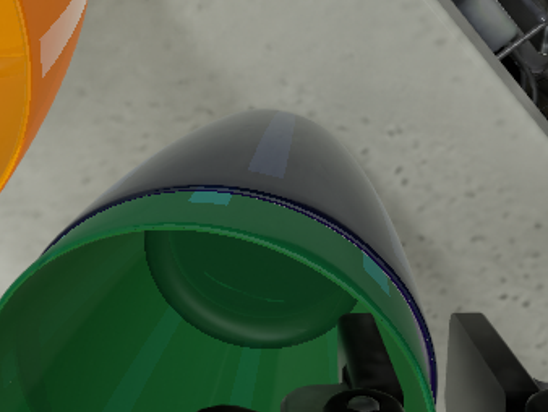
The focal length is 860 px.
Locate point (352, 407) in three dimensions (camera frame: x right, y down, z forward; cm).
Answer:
(1.1, 2.9, 12.3)

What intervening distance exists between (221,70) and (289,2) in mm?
23

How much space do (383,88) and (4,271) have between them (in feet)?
0.391

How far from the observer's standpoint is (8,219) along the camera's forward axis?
236 mm

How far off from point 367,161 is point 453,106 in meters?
0.024

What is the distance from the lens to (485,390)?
0.144m

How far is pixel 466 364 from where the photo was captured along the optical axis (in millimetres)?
157

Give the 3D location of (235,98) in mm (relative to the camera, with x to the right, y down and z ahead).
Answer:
(-10, -26, 214)

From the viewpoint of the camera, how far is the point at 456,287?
0.754 ft

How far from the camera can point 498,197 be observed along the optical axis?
0.218 meters

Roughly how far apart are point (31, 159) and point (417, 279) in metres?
0.108

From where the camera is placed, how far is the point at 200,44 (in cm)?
20.9

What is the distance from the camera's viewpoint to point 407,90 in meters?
0.209

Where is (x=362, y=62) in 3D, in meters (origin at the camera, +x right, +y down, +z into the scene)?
(0.020, -0.033, 0.207)

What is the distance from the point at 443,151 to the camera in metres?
0.214

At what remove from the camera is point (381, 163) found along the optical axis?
217 mm
